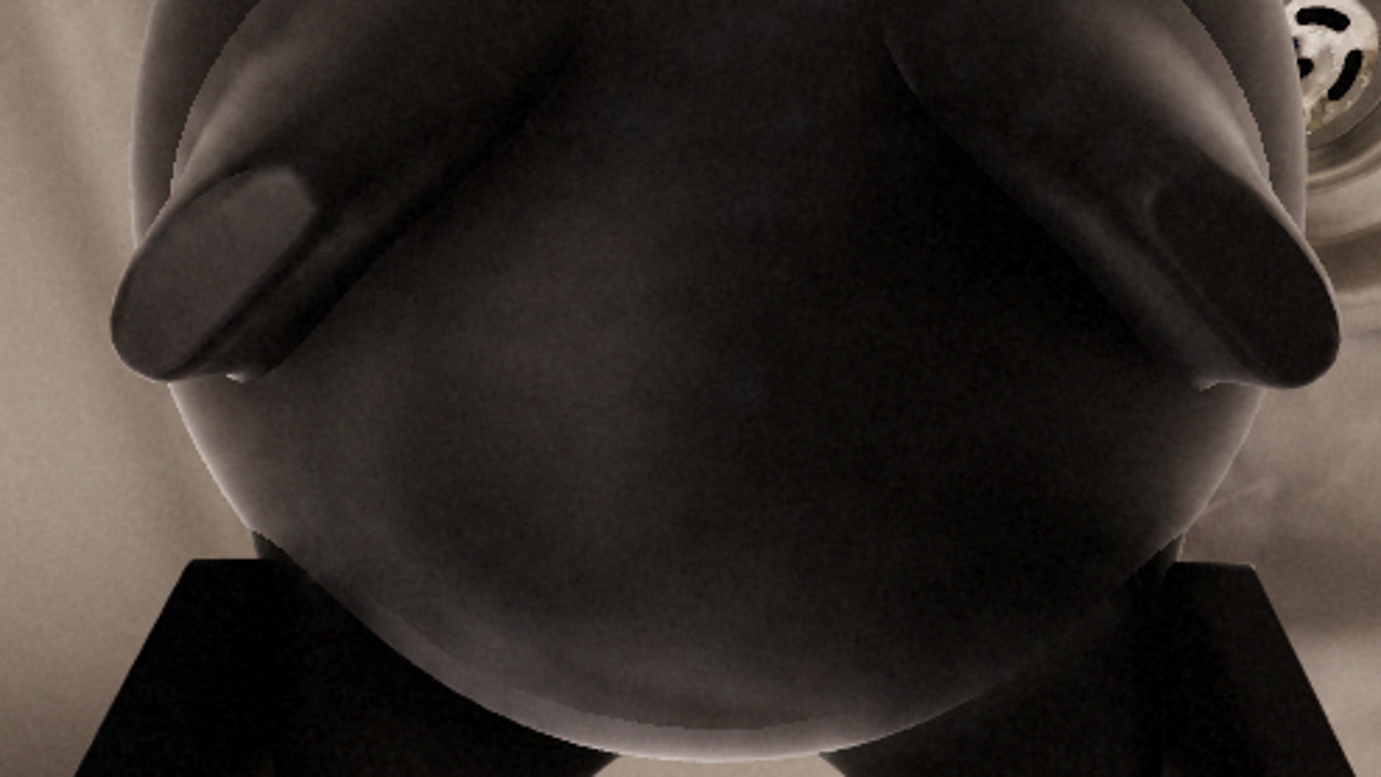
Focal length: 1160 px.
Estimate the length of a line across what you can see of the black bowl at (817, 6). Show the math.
Real size: about 6.5 cm
Edges: (134, 237), (1304, 230)
Size in pixels = sqrt((1304 - 134)^2 + (237 - 230)^2) = 1170 px
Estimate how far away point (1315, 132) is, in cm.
32.1
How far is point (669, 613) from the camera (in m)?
0.088
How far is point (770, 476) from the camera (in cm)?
8.0
